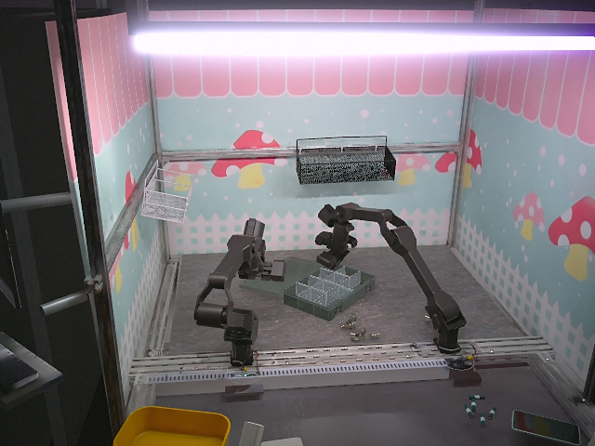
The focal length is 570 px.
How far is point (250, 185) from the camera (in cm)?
227.6
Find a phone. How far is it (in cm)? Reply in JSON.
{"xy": [531, 423], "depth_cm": 138.0}
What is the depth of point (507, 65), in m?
1.914
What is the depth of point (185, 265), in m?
2.207
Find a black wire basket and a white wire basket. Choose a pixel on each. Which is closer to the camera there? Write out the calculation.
Black wire basket: at (389, 166), depth ≈ 211.2 cm
White wire basket: at (147, 197), depth ≈ 180.2 cm
Depths: 180.2 < 211.2
Closer to the camera: white wire basket
